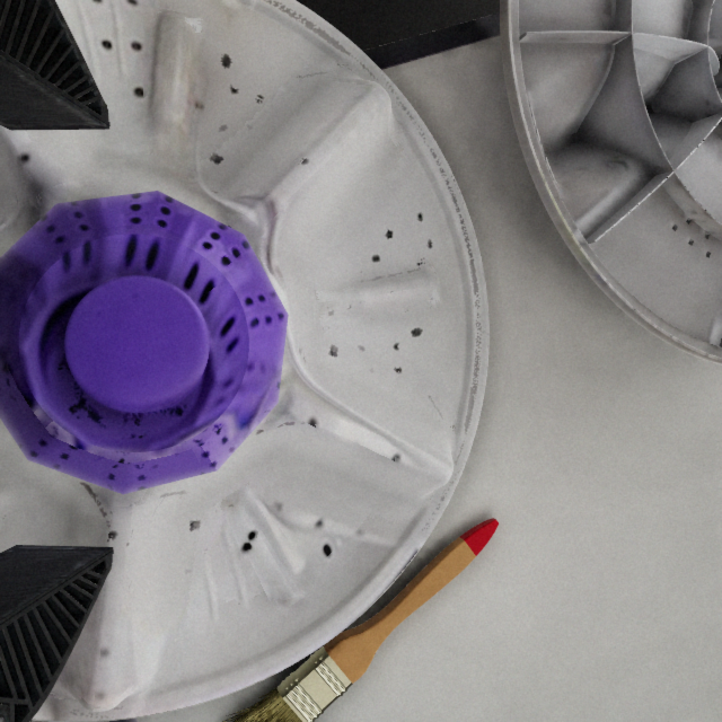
Input: Straight-line distance, the surface at <309, 334> to the brush at <306, 693>, in millimetres? Tell me briefly.
Output: 167 mm
Input: Which of the surface at <472, 606> or the surface at <173, 590> is the shorter distance from the camera? Tell me briefly.
Output: The surface at <173, 590>, I think.
Input: Tell me how much more distant the surface at <685, 116> is than the surface at <309, 334>. I need it in millimetres. Answer in a sentence.
Output: My estimate is 45 mm.
Input: Distance from camera to the brush at <306, 693>: does it exceed 500 mm?
Output: No
Input: Camera distance of the surface at <705, 447>, in millimetres? Answer in a sentence.
Output: I'd say 384 mm.
Input: Identify the one closer to the camera: the surface at <569, 314> or the surface at <192, 126>. Tell me briefly.
Output: The surface at <192, 126>, it seems.
Input: Between the surface at <705, 447> and the surface at <472, 606>, what's the distance, in millimetres? Answer in a sentence.
Output: That's roughly 167 mm.
